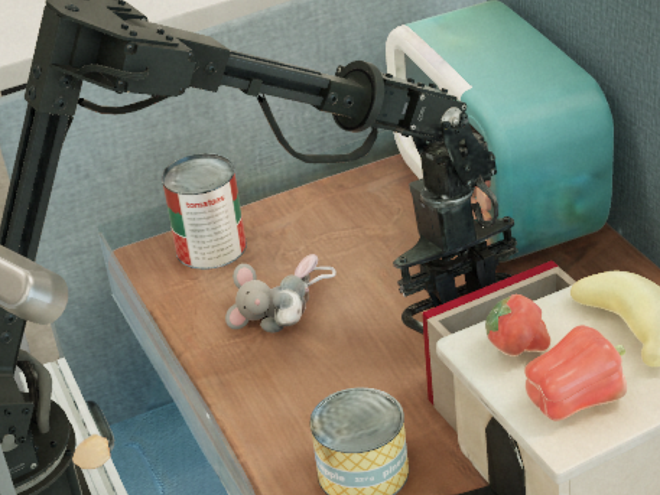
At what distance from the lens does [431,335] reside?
104.1 centimetres

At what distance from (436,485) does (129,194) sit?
0.457m

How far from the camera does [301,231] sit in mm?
1292

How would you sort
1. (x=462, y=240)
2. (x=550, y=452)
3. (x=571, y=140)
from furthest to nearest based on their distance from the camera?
(x=571, y=140)
(x=462, y=240)
(x=550, y=452)

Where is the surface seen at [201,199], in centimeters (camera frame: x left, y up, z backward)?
(10.8, 4.0, -121.7)

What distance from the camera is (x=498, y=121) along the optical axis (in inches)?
44.78

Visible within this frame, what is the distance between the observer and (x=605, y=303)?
0.982m

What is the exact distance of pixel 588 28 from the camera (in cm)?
118.6

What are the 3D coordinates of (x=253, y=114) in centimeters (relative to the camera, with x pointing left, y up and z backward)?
(7.2, 12.5, -135.9)

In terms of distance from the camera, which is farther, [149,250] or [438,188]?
[149,250]

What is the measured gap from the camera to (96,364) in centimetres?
136.6

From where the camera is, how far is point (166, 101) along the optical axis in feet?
4.328

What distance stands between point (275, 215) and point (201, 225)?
4.11 inches

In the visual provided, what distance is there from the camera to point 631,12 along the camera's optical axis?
1117 millimetres

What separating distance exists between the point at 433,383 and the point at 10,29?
2.373ft

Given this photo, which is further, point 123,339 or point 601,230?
point 123,339

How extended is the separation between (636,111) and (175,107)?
16.57 inches
